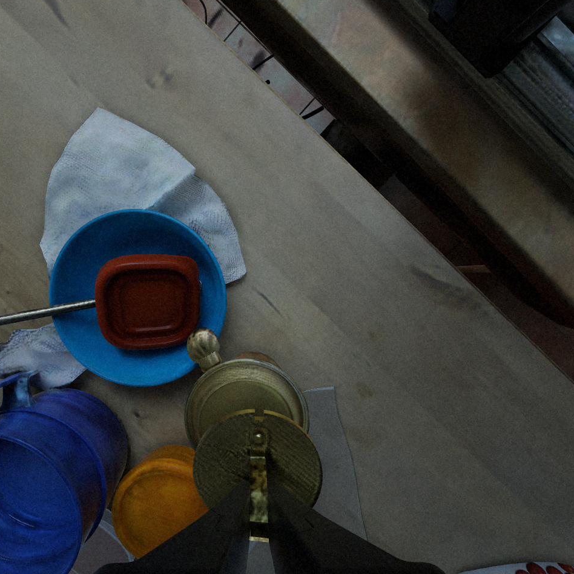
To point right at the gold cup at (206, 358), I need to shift 29 millimetres to the left and 43 millimetres up.
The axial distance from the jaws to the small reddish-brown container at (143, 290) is 76 millimetres.
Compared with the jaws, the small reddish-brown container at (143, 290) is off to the left.
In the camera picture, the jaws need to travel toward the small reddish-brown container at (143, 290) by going up.
